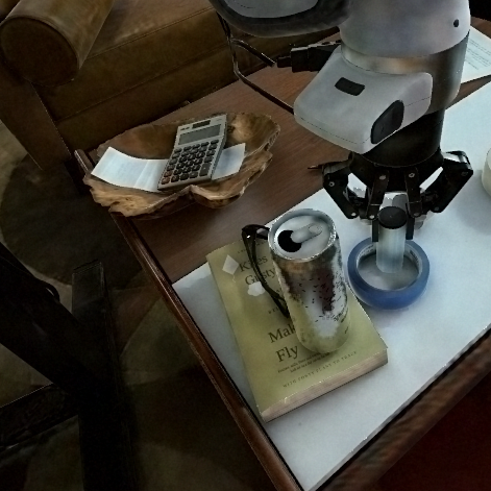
### Guess how far the wooden dish at pixel (251, 129) is from the lens. [cm] Answer in a sentence.
The z-distance from the camera to the wooden dish at pixel (251, 129) is 71.1 cm.

### which of the speckled cylinder at pixel (307, 278) and the white paper slip at pixel (113, 173) does the camera see from farther away
Answer in a sentence.
Comparing the speckled cylinder at pixel (307, 278) with the white paper slip at pixel (113, 173), the object at greater depth is the white paper slip.

### Teleop here, how wide is the speckled cylinder at pixel (307, 278) so I can set the jaws, in cm? Answer in a sentence.
To fit around the speckled cylinder at pixel (307, 278), the fingers should spread 5.4 cm.

